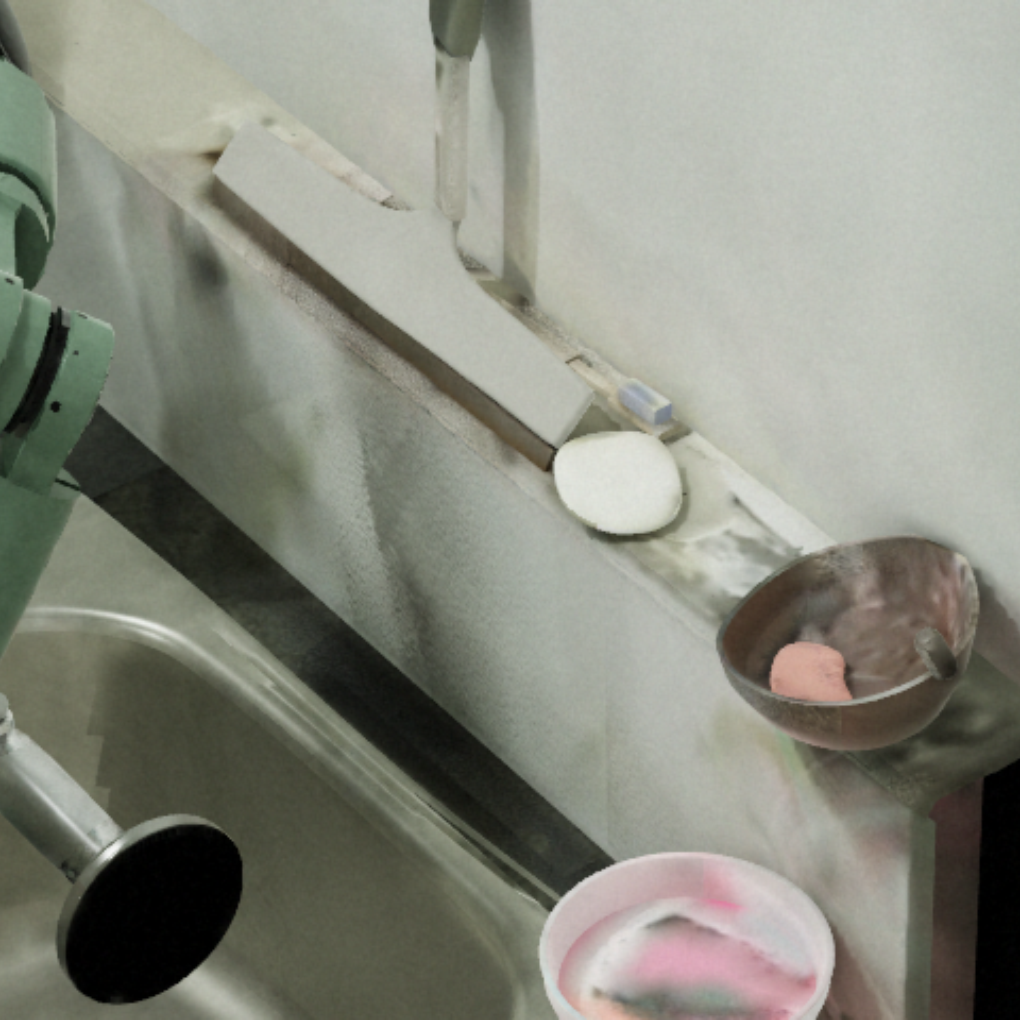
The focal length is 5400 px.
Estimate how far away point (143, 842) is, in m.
1.787
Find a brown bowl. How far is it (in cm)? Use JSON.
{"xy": [865, 596], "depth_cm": 211.2}
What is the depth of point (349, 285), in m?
2.294
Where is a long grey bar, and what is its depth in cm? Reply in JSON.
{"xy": [406, 279], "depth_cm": 227.7}
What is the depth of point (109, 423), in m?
2.525
